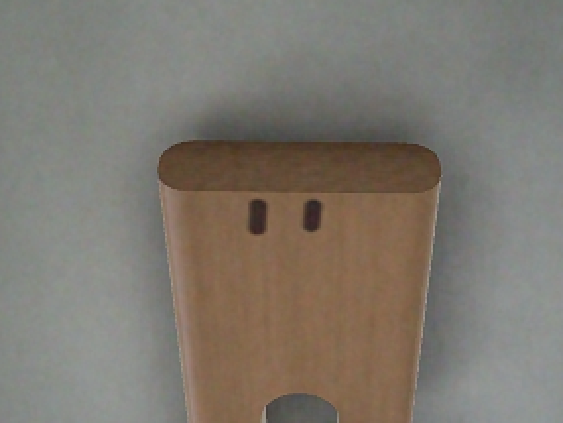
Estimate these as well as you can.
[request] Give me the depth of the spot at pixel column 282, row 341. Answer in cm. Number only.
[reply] 10.8
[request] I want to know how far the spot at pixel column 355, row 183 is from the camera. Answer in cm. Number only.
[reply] 9.6
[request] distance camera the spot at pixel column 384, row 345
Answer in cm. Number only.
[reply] 10.8
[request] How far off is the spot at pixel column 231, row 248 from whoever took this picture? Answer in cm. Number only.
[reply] 10.0
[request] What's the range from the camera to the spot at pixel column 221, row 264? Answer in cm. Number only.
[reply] 10.2
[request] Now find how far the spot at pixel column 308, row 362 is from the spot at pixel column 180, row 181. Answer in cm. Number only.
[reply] 2.7
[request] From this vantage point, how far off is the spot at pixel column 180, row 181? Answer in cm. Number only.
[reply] 9.7
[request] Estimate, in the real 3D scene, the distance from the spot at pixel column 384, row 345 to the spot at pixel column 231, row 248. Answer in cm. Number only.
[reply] 2.1
